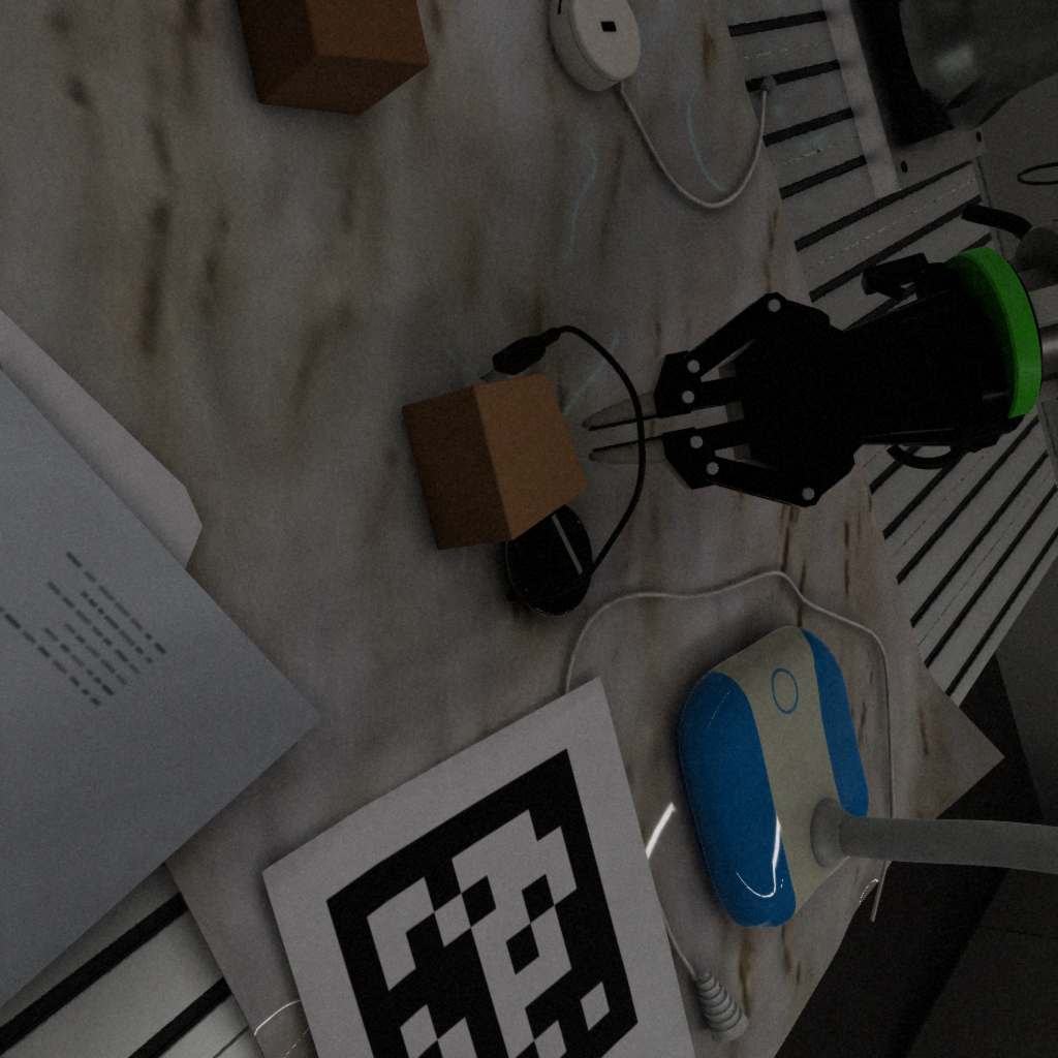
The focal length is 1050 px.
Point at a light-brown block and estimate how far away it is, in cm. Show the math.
Location: (508, 455)
Opposite edges: (478, 384), (517, 537)
Span in pixels = √((517 - 478)² + (537 - 384)²) = 158 px
Actual span ≈ 7.0 cm
Distance from the camera = focal length × actual span / span in pixels = 1050 × 7.0 / 158 = 46.5 cm
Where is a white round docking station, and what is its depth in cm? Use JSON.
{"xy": [600, 31], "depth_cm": 60.4}
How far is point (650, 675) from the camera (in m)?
0.61
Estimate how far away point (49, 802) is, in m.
0.35
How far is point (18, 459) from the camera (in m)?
0.36
